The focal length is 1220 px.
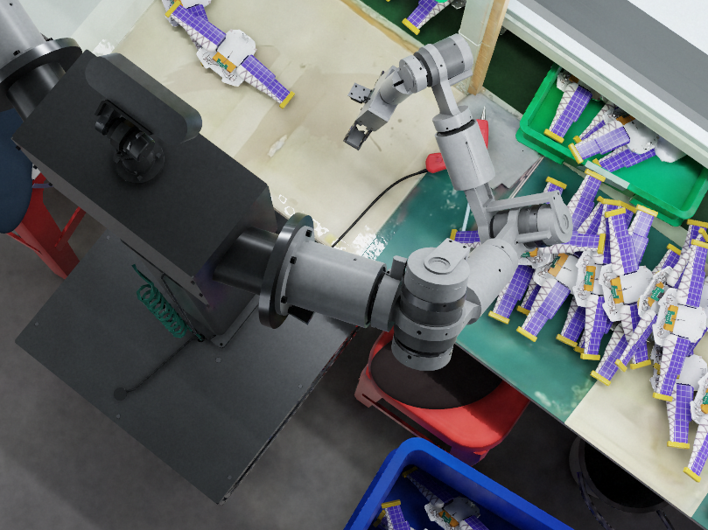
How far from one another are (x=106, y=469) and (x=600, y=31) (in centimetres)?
201.0

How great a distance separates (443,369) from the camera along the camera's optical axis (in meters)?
2.521

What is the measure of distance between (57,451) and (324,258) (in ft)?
5.157

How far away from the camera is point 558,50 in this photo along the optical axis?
2059mm

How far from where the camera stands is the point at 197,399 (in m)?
2.602

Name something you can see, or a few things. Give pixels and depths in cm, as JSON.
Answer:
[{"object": "red stool", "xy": [502, 408], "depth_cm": 253.4}, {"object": "black bucket", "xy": [640, 499], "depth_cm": 282.0}]

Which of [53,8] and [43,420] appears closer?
[53,8]

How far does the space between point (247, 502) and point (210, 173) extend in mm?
1510

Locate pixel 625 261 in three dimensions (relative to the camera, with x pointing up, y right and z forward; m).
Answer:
(0.007, 0.490, 2.218)

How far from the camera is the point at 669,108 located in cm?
201.9

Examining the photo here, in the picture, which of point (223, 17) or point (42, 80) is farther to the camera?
point (223, 17)

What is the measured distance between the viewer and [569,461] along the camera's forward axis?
2.994m

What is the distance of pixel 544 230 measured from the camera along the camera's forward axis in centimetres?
191.8

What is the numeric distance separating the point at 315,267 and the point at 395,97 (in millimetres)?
440

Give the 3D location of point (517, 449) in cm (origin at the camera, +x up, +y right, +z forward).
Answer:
(-45.4, 40.1, 300.4)

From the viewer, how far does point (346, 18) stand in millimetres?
2432

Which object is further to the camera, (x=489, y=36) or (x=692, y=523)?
(x=692, y=523)

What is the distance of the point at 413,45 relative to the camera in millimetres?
2423
